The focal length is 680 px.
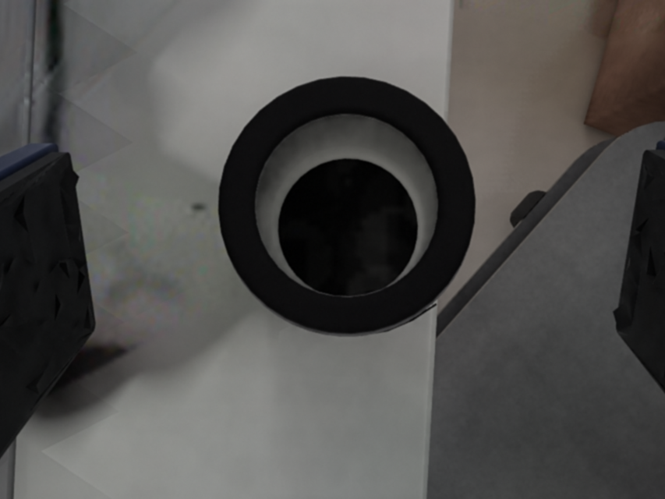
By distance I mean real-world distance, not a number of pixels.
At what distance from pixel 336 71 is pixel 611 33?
89.2cm

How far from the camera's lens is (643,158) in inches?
3.33

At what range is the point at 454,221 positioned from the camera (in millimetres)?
73

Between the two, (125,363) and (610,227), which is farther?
(610,227)

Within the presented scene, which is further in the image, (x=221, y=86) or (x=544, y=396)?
(x=544, y=396)

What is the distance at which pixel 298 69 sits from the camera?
0.187 m

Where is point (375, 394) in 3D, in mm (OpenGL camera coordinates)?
(12, -40, -187)

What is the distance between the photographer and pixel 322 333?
3.24 inches

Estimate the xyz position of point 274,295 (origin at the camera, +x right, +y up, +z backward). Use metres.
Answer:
(-0.006, -0.005, -0.074)

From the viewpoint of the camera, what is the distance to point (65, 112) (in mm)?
189

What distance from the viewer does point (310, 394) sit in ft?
0.616

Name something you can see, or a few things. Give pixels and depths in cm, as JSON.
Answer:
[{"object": "black thread cone", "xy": [255, 204], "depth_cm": 7.5}]

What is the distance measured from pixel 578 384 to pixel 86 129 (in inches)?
20.97

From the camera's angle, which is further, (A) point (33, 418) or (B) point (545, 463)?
(B) point (545, 463)

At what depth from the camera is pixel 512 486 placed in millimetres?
612

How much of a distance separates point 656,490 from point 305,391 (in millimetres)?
543

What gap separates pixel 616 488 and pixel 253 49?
0.571 metres

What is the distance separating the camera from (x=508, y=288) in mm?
610
